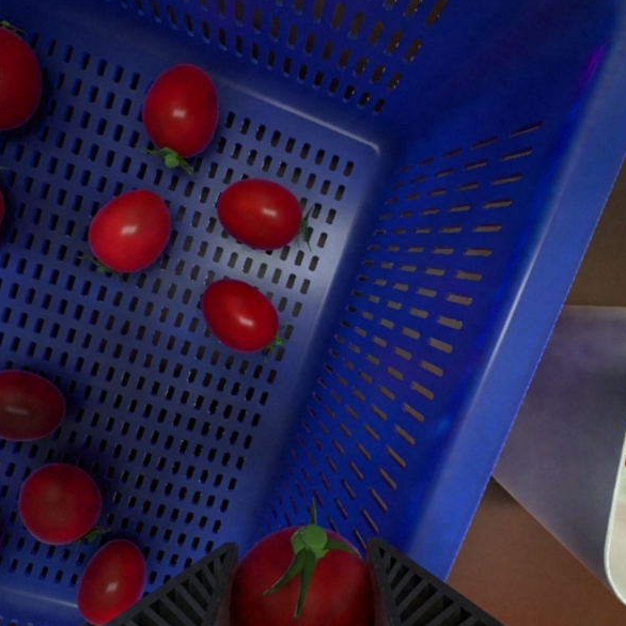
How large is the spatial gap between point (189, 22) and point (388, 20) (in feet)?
0.35

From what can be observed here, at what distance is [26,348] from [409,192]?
18.8cm

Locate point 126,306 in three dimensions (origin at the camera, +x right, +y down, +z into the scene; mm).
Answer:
(-88, -3, 196)

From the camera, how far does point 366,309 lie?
0.18 m

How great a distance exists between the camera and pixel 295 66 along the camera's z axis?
0.18 m

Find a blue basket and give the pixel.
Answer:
[595,72]

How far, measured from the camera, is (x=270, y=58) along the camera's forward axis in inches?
7.98

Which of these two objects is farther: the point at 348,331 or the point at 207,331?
the point at 207,331

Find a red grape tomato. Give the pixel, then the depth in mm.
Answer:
(293, 598), 75 mm

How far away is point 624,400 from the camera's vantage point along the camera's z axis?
5.54 inches

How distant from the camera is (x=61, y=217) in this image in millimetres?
189

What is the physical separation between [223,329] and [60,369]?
3.41 inches

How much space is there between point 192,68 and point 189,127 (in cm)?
2.4

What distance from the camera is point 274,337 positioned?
185 millimetres

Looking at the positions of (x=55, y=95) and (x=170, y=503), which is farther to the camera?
(x=170, y=503)

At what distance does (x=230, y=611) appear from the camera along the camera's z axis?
0.267ft

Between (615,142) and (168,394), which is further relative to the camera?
(168,394)

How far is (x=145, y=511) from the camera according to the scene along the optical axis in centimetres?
21.8

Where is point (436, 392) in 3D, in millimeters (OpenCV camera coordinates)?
(35, 23, 120)
